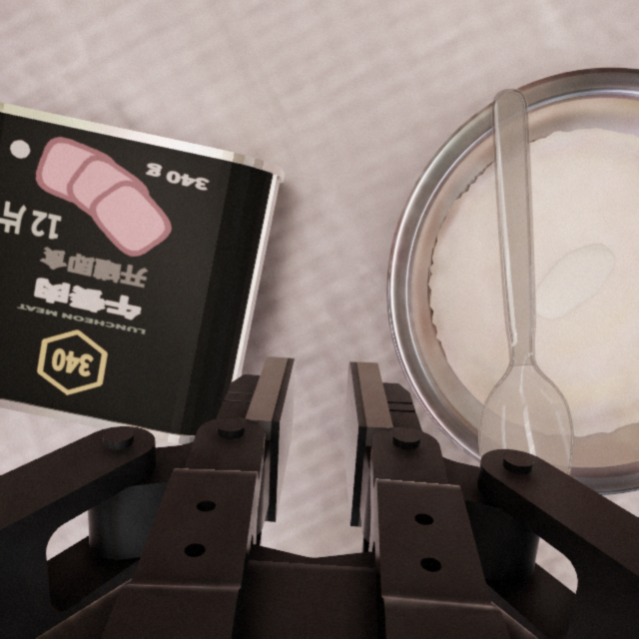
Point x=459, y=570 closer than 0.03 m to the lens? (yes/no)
no

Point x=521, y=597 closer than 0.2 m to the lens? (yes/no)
yes

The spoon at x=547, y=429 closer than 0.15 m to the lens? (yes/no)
no

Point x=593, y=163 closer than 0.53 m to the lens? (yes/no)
yes

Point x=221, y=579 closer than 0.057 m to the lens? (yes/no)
no

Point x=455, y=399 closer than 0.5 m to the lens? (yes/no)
yes

